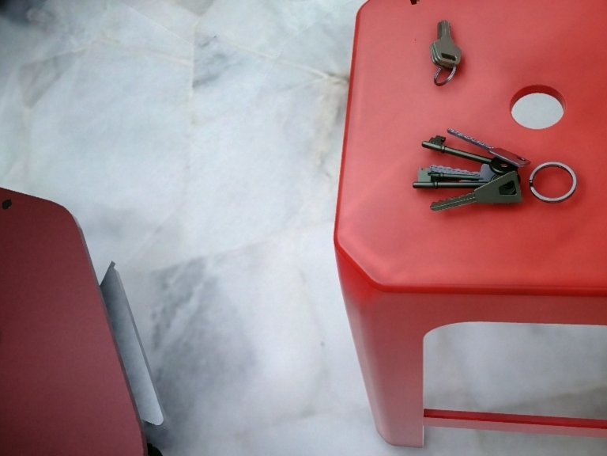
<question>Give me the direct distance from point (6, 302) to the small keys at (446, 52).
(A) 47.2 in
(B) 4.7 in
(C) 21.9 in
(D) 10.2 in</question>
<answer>C</answer>
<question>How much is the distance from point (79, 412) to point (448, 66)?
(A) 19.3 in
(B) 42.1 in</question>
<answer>A</answer>
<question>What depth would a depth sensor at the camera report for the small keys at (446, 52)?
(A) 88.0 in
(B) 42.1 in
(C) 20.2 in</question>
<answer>C</answer>
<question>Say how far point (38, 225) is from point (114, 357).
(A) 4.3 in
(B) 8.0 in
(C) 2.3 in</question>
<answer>B</answer>
